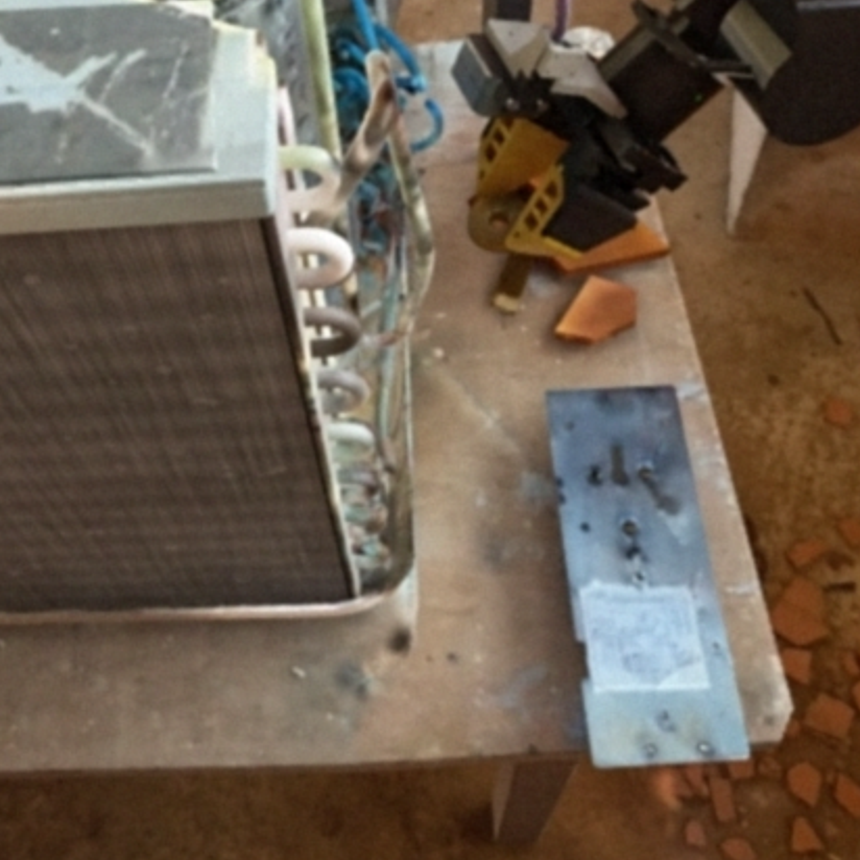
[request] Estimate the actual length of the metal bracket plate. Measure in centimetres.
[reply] about 19.2 cm
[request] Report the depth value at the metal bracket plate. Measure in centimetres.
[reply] about 56.4 cm
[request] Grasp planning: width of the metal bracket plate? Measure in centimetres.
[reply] about 7.0 cm
